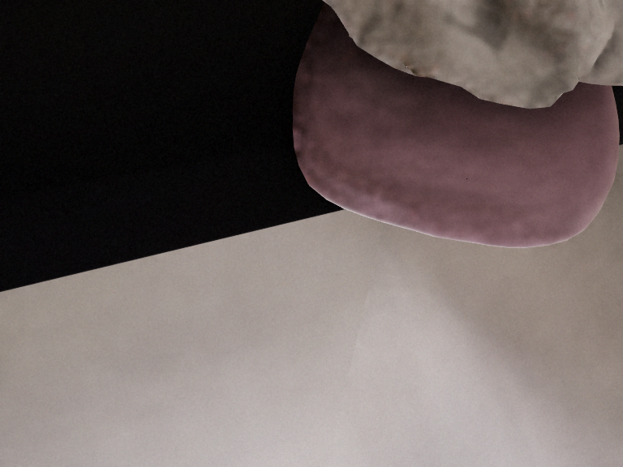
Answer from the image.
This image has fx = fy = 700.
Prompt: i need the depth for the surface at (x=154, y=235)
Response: The camera is 9.9cm from the surface at (x=154, y=235).

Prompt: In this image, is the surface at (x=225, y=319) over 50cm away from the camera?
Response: no

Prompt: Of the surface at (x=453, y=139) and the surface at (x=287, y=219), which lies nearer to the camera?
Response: It looks like the surface at (x=453, y=139) is nearer.

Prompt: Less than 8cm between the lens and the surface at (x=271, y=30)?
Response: no

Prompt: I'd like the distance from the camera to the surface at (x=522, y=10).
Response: Around 7.2cm.

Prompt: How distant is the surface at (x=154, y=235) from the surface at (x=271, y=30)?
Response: About 4.4cm apart.

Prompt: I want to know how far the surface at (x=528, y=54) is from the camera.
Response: Close to 7.2cm.

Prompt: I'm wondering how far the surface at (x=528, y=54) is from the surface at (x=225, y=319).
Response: About 21.5cm.

